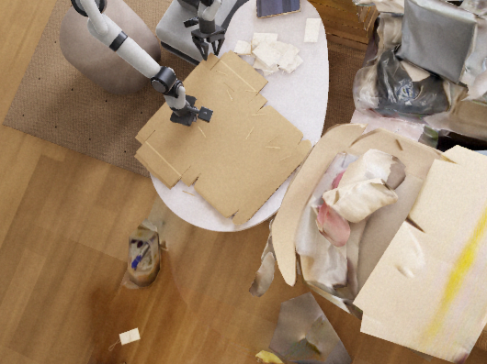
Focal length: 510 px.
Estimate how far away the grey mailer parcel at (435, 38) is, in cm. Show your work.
Actual size ≈ 23.4 cm
Edges: (422, 69), (451, 2)
Size in pixels = √((451 - 422)² + (69 - 2)²) = 73 px
Distance from the camera = focal length · actual size / size in pixels = 510 · 23.4 / 73 = 163.5 cm
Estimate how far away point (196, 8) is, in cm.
210.0
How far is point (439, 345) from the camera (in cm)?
120.6
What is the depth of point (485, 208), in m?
1.234
